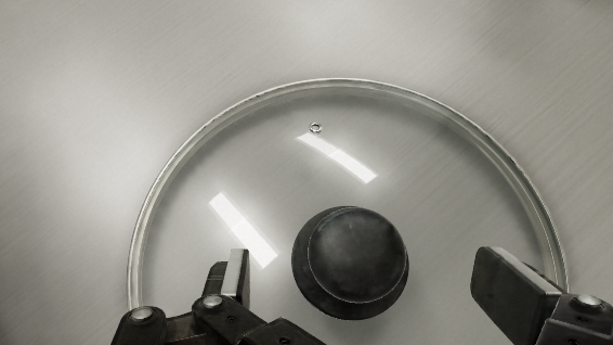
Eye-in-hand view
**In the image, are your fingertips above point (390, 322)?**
Yes.

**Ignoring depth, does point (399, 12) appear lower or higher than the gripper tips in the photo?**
Point (399, 12) is higher in the photo.

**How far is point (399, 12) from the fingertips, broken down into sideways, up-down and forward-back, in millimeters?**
54mm right, 107mm up and 172mm forward in the hand's frame.

